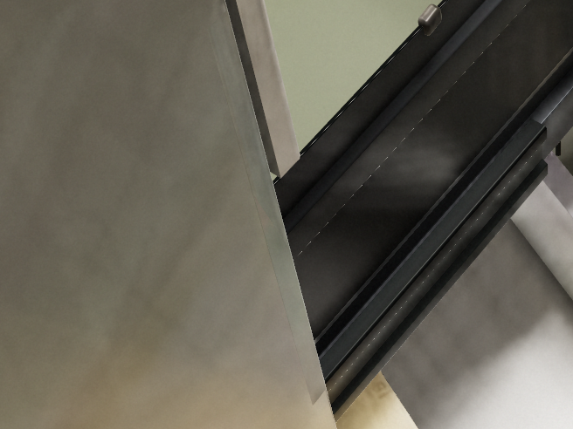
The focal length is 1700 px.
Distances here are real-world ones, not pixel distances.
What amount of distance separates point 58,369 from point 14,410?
0.082 feet

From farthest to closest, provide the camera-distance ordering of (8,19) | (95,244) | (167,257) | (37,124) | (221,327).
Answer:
(221,327) → (167,257) → (95,244) → (37,124) → (8,19)

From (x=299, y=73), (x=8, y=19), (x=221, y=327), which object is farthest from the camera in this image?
(x=299, y=73)

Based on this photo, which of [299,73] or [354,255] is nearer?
[354,255]

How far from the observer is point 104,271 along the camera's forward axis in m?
0.682

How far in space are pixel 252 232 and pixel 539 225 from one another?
20.84 inches

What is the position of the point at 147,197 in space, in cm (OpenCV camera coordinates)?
(-5.6, -0.7, 68.0)

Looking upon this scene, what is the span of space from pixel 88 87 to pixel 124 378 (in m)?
0.172

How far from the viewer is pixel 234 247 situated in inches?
29.85

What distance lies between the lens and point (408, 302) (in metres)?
1.022

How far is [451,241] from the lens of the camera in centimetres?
101.7

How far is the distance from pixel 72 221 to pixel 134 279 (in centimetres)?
6.5

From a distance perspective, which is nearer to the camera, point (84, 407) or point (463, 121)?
point (84, 407)

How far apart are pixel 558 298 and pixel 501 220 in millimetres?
222

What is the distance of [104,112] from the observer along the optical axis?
0.627 metres

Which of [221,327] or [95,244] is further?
[221,327]

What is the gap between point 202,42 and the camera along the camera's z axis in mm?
656

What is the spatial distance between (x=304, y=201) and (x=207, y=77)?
206mm

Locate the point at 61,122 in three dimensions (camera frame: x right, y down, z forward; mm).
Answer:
(-80, -33, 610)

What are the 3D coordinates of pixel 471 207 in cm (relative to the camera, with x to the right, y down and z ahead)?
(11.1, -0.4, 102.4)

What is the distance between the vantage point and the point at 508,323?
1.263 metres

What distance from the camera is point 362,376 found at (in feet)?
3.331

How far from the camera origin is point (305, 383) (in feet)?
2.931
